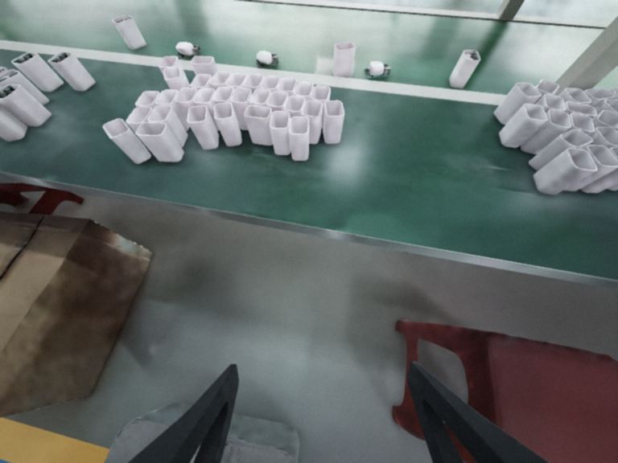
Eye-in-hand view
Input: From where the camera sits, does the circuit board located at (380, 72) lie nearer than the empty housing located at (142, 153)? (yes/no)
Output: No
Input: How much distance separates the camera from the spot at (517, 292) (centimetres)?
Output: 100.6 centimetres
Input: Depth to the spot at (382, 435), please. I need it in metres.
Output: 0.773 metres
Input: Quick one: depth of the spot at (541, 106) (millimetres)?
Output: 353 millimetres
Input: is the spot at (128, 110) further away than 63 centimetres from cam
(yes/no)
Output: No
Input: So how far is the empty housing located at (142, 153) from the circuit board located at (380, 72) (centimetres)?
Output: 51.7 centimetres
